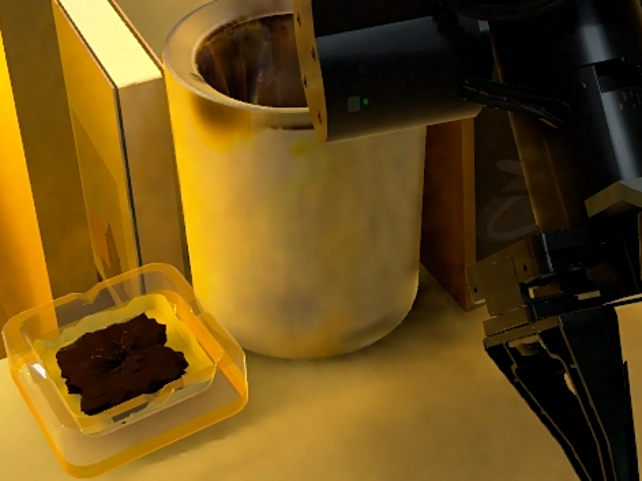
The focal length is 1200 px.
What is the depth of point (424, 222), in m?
0.681
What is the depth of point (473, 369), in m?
0.628
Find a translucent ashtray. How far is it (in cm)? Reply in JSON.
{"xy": [154, 359], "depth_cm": 60.0}
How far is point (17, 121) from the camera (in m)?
0.586
